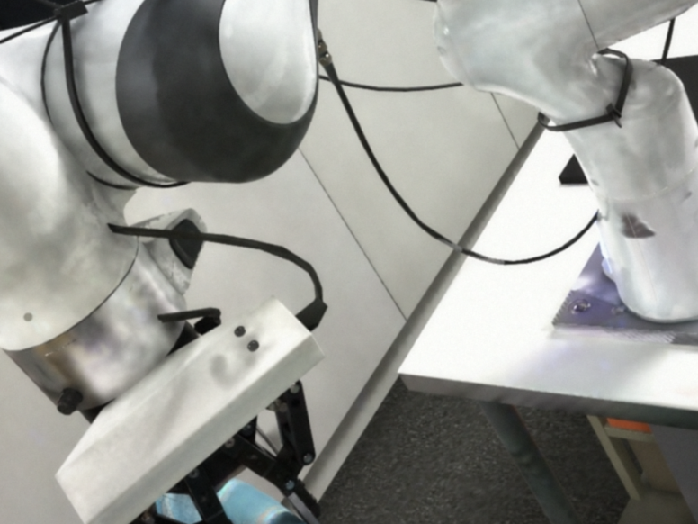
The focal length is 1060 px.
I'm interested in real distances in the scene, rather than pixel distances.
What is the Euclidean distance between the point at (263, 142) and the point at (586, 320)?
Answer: 2.3 ft
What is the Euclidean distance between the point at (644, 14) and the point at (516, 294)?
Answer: 1.4 ft
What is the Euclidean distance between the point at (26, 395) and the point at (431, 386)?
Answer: 2.6 ft
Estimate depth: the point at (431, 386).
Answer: 4.0 ft
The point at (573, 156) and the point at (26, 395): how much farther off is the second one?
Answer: 1.0 ft
